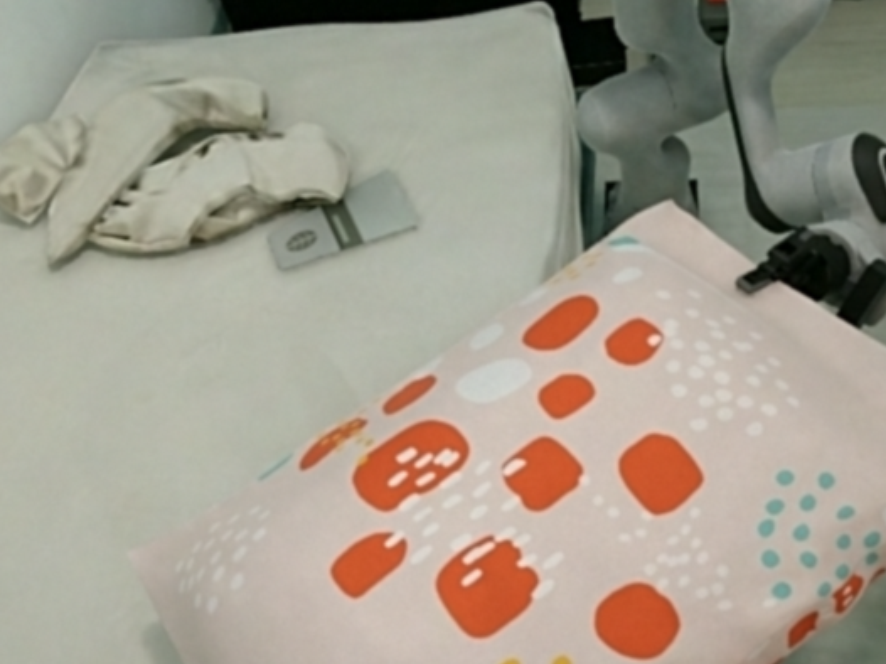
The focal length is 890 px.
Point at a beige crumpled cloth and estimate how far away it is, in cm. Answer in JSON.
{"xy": [238, 192], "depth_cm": 131.7}
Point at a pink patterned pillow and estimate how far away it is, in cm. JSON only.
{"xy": [411, 663], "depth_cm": 66.1}
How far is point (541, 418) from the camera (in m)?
0.750
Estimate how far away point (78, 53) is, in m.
1.692
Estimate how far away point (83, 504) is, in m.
1.112
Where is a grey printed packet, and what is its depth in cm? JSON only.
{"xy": [288, 243], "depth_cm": 127.9}
